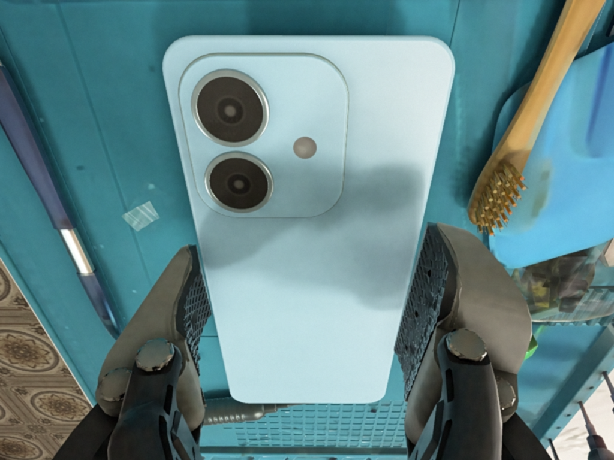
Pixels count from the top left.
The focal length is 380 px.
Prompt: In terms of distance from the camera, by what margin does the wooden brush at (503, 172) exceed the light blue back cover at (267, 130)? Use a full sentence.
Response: The depth gap between the light blue back cover at (267, 130) and the farther wooden brush at (503, 172) is 25 millimeters.

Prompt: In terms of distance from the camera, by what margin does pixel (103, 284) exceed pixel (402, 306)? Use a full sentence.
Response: The depth gap between pixel (402, 306) and the farther pixel (103, 284) is 27 millimeters.

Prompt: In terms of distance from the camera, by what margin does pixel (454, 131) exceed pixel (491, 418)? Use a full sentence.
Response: The depth gap between pixel (491, 418) and the farther pixel (454, 131) is 65 millimeters.

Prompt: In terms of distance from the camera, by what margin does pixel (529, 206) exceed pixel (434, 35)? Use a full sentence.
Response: The depth gap between pixel (434, 35) and the farther pixel (529, 206) is 27 millimeters.

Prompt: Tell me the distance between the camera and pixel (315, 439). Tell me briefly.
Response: Along the camera's viewing axis, pixel (315, 439) is 265 millimeters out.

